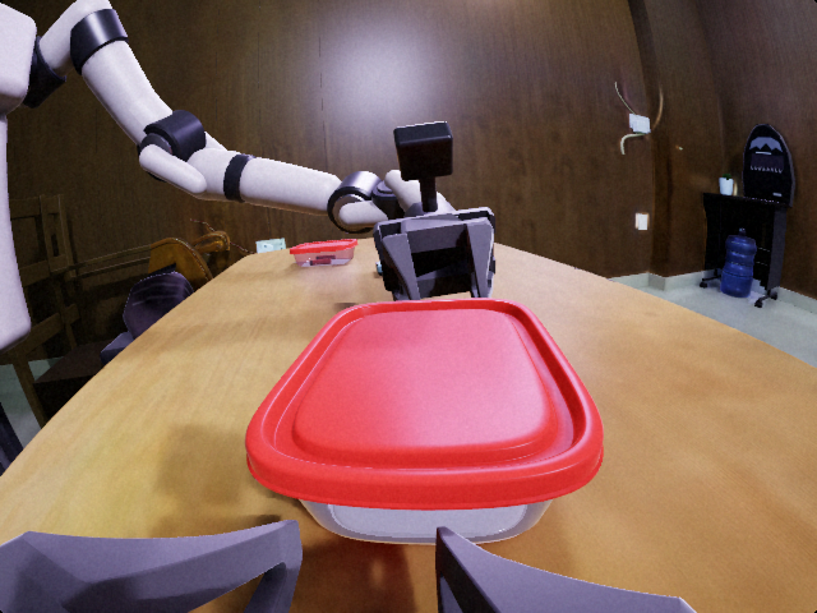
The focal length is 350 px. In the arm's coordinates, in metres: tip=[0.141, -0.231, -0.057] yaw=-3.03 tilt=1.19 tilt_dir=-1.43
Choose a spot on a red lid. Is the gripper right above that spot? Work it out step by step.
Red lid: pixel (467, 405)
Going straight down, the gripper lands at: (379, 583)
Gap right in the picture ≈ 0.033 m
Gap up in the picture ≈ 0.038 m
Picture right, in the arm's axes = (cos(yaw), sin(yaw)) = (cos(-3.03), sin(-3.03)) = (-0.994, -0.111)
Picture up, in the arm's axes = (-sin(yaw), cos(yaw)) = (0.111, -0.994)
Move = gap right × picture right + gap up × picture up = 0.033 × (-0.994, -0.111) + 0.038 × (0.111, -0.994) = (-0.029, -0.041) m
New position = tip + move = (0.141, -0.231) + (-0.029, -0.041) = (0.112, -0.272) m
Length of the move = √((-0.029)² + (-0.041)²) = 0.050 m
Lined up (within 0.02 m)? 0.050 ≥ 0.02, so no
